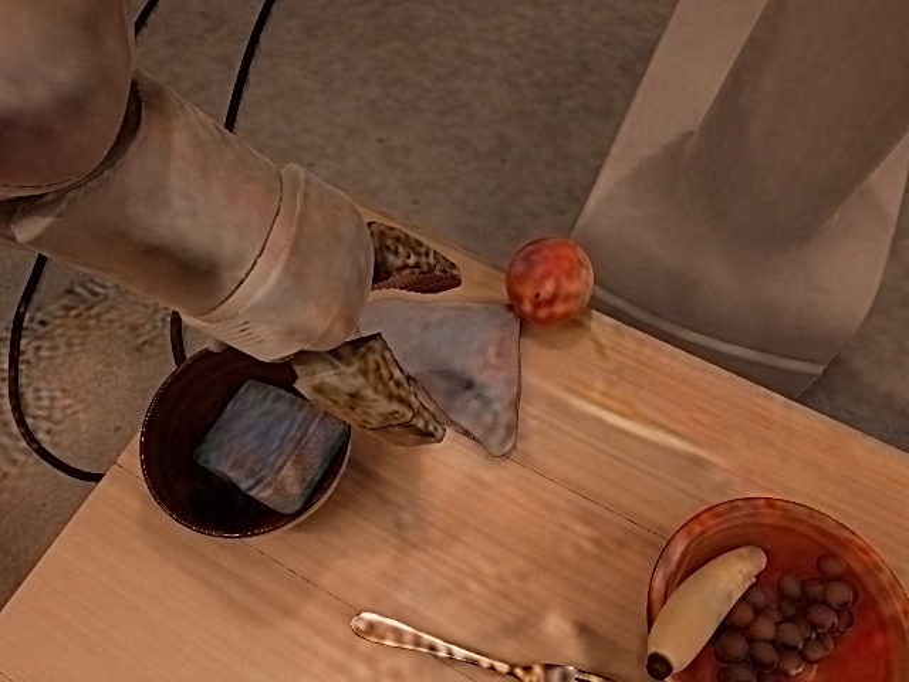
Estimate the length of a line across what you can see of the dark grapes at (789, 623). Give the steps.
Physical span ≈ 10.0 cm
Endpoints: (714, 656), (859, 593)
Apparent span = √((859 − 714)² + (656 − 593)²) = 158 px
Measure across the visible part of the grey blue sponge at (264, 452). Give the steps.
Physical span ≈ 6.9 cm
Endpoints: (242, 490), (299, 396)
Apparent span = √((299 − 242)² + (490 − 396)²) = 110 px
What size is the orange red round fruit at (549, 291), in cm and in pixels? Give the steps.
Physical span ≈ 6.9 cm
Endpoints: (549, 237), (549, 325)
Apparent span = 325 − 237 = 88 px
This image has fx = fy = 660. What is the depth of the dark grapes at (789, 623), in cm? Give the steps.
Distance from the camera = focal length × physical span ÷ apparent span = 660 × 10.0 ÷ 158 = 41.8 cm
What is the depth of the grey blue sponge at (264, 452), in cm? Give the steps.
Distance from the camera = focal length × physical span ÷ apparent span = 660 × 6.9 ÷ 110 = 41.4 cm
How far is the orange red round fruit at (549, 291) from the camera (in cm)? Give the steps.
Distance from the camera = focal length × physical span ÷ apparent span = 660 × 6.9 ÷ 88 = 51.8 cm
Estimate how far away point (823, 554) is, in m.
0.435
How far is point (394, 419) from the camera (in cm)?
36.7
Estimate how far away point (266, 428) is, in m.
0.446
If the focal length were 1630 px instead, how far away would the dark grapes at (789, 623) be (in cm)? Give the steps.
Distance from the camera = focal length × physical span ÷ apparent span = 1630 × 10.0 ÷ 158 = 103.2 cm
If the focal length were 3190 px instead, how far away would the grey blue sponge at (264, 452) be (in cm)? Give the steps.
Distance from the camera = focal length × physical span ÷ apparent span = 3190 × 6.9 ÷ 110 = 200.1 cm
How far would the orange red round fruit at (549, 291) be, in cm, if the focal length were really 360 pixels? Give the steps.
Distance from the camera = focal length × physical span ÷ apparent span = 360 × 6.9 ÷ 88 = 28.2 cm
